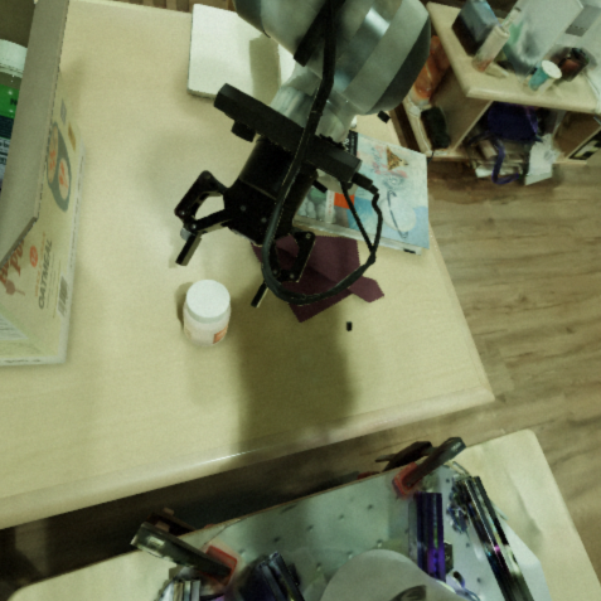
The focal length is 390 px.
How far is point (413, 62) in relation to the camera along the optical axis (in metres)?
0.33

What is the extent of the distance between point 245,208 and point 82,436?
29.2cm

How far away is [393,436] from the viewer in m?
1.29

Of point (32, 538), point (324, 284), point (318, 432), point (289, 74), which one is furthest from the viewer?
point (32, 538)

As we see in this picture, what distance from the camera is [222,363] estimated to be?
1.597 feet

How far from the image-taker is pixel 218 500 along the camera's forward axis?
109.7 centimetres

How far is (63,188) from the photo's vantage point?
1.497 ft

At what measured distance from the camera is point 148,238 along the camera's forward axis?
20.92 inches

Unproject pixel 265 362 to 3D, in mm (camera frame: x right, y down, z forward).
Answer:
(-42, 80, 500)

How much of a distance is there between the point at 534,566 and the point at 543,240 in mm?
1775

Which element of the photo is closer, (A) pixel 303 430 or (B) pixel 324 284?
(A) pixel 303 430

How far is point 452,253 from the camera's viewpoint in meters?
1.69

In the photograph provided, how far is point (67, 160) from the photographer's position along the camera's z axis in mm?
473

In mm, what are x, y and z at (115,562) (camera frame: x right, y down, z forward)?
(-189, 272, 414)

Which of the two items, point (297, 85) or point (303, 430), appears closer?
point (297, 85)

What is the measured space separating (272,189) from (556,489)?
1.973 ft

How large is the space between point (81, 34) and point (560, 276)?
78.08 inches
